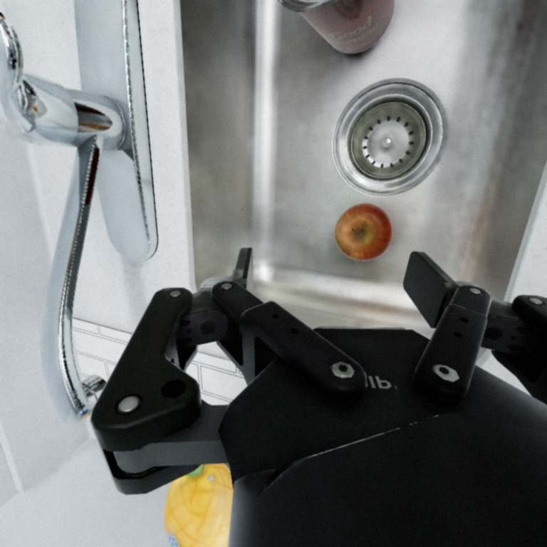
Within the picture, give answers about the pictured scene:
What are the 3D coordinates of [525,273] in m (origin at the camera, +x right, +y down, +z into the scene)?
(0.165, 0.000, 0.205)

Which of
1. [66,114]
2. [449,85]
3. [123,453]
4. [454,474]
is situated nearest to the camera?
[454,474]

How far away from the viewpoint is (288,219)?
41.5 centimetres

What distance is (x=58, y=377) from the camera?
0.188m

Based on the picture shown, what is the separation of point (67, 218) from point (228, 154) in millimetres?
190

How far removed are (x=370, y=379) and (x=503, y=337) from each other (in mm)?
69

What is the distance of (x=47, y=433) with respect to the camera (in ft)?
1.386

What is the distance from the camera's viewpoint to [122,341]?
0.383m

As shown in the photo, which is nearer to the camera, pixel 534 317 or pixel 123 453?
pixel 123 453

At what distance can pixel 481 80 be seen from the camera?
0.298 m

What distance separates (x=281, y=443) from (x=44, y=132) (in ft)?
0.808

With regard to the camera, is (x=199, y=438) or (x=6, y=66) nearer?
(x=199, y=438)

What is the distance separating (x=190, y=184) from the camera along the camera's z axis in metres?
0.301

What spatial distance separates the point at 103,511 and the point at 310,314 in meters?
0.436

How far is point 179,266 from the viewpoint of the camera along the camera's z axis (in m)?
0.318

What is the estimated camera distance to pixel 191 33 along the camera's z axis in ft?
0.883

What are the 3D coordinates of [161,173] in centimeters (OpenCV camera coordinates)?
(-10.5, -9.3, 29.2)

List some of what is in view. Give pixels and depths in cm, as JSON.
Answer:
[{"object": "sink drain strainer", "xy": [373, 136], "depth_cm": 37.4}, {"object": "red apple", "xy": [362, 221], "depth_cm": 32.8}]
